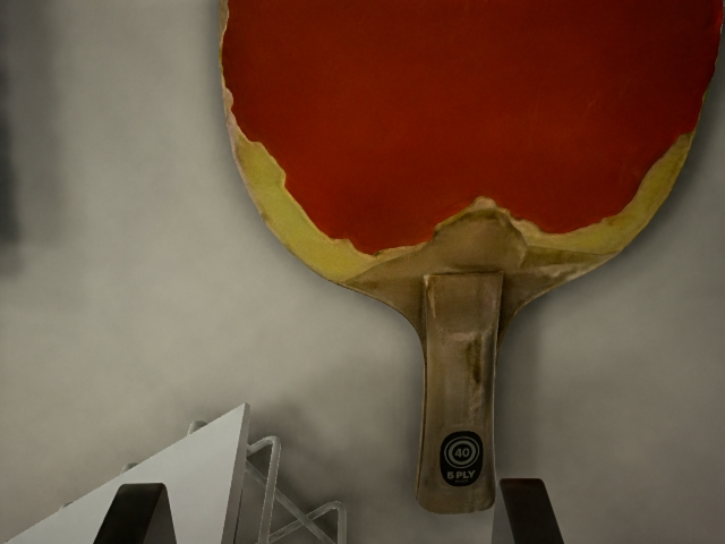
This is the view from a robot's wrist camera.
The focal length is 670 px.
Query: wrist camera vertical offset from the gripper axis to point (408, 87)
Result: 5.0 cm up.
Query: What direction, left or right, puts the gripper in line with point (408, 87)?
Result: Right.
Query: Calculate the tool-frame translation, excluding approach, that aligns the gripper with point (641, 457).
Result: 12.5 cm right, then 11.0 cm down.
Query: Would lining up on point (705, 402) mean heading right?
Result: Yes.
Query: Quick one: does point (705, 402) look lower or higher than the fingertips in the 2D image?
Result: Higher.
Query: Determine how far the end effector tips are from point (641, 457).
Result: 21.6 cm.
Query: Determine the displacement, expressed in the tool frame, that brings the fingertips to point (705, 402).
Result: 14.6 cm right, then 8.2 cm down, then 13.8 cm forward.
